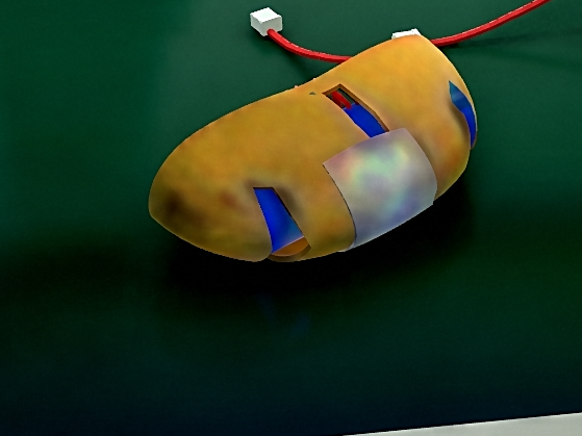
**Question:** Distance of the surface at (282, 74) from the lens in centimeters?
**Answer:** About 56.9cm.

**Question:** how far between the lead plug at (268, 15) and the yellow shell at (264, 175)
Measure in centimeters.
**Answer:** About 11.7cm.

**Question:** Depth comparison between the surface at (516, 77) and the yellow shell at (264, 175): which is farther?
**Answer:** The surface at (516, 77).

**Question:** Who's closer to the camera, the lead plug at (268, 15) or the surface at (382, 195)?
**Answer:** The surface at (382, 195).

